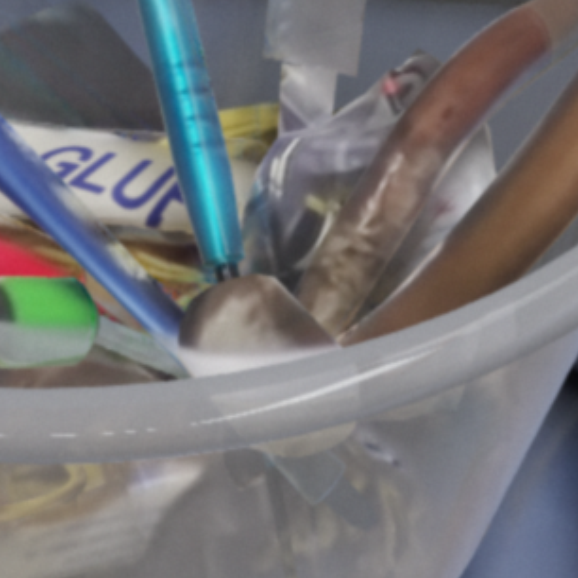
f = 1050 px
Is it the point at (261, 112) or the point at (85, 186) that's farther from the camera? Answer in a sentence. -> Seen from the camera, of the point at (261, 112) and the point at (85, 186) the further one is the point at (261, 112).
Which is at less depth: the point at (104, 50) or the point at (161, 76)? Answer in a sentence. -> Of the point at (104, 50) and the point at (161, 76), the one in front from the camera's view is the point at (161, 76).
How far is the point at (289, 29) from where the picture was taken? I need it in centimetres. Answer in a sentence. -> The point at (289, 29) has a depth from the camera of 18.3 cm.
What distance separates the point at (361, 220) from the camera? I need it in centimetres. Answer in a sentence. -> Looking through the camera, the point at (361, 220) is about 15.7 cm away.
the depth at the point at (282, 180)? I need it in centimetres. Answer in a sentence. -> The distance from the camera to the point at (282, 180) is 16.0 cm.
